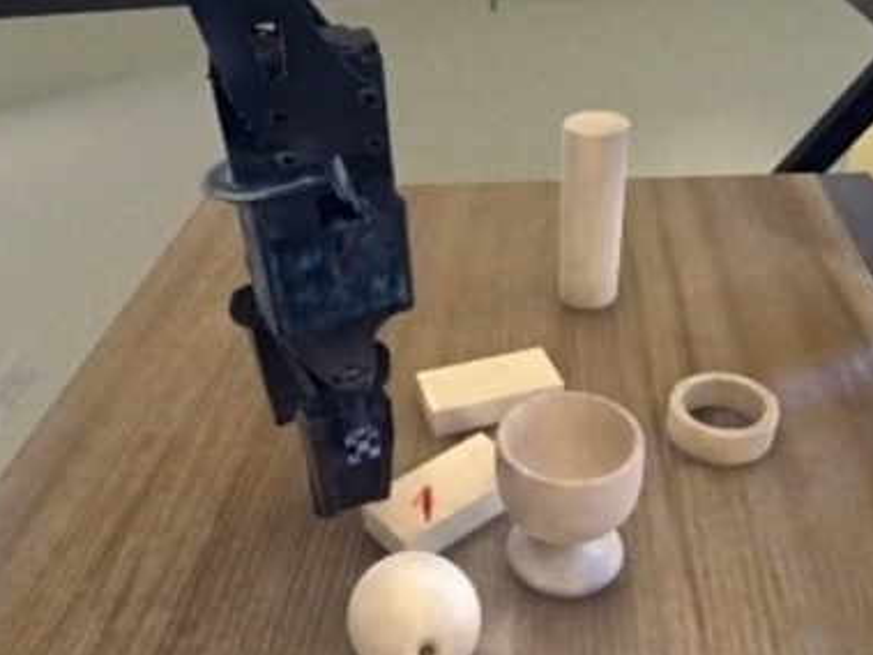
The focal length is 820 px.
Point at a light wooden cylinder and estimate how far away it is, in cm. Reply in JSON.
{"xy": [604, 194], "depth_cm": 38.8}
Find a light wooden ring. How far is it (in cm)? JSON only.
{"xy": [758, 400], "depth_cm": 34.2}
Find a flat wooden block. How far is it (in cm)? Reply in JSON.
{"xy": [464, 390], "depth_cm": 36.1}
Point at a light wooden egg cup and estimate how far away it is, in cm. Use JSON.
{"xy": [570, 515], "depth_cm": 25.7}
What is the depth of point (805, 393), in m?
0.362
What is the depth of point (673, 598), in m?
0.285
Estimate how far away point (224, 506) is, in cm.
34.0
